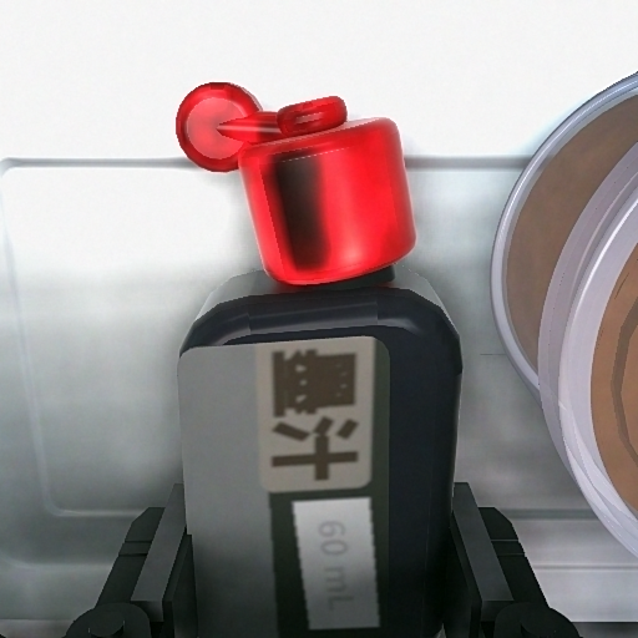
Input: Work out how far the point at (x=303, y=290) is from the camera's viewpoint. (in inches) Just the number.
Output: 4.5
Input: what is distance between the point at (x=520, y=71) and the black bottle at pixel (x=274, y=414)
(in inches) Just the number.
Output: 3.1
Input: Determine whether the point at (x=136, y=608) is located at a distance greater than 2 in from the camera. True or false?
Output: true
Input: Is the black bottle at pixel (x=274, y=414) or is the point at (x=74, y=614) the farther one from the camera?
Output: point at (x=74, y=614)
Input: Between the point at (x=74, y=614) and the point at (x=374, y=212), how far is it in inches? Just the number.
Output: 5.1
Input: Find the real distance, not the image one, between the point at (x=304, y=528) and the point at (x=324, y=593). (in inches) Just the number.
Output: 0.6
